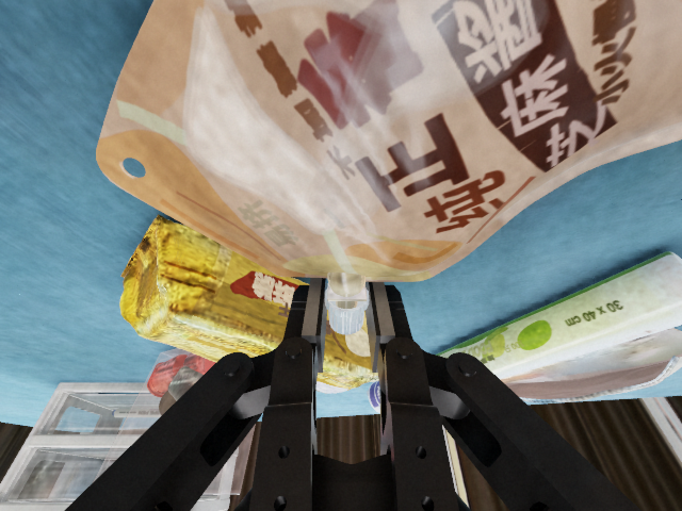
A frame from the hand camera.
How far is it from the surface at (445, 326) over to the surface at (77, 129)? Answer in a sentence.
The distance of the surface at (445, 326) from the surface at (77, 129) is about 265 mm.
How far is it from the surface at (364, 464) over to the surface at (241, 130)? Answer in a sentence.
The distance of the surface at (364, 464) from the surface at (241, 130) is about 84 mm.
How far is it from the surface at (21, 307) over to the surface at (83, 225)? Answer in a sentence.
The distance of the surface at (21, 307) from the surface at (83, 225) is about 142 mm.
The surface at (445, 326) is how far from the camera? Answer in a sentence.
The depth at the surface at (445, 326) is 248 mm.
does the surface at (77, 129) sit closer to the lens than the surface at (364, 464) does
No.
